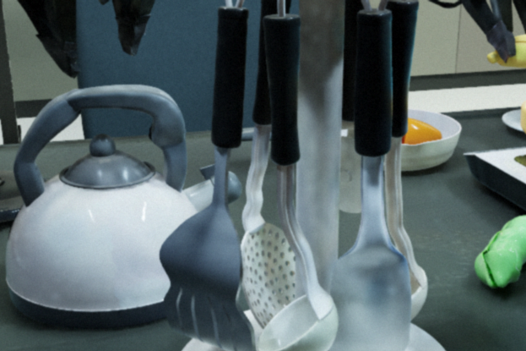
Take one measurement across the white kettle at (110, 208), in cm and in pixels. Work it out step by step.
True size ~ 13.8 cm
Endpoints: (99, 328), (122, 84)
Size in the image = sqrt((122 - 99)**2 + (328 - 84)**2) = 245 px
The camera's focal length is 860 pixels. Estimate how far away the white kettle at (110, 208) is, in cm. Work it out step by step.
Depth = focal length * true size / size in the image = 860 * 13.8 / 245 = 48.4 cm
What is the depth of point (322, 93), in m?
0.361
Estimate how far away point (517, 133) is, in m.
0.854
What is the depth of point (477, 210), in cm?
65.4
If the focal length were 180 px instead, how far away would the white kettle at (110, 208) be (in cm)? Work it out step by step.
Depth = focal length * true size / size in the image = 180 * 13.8 / 245 = 10.1 cm
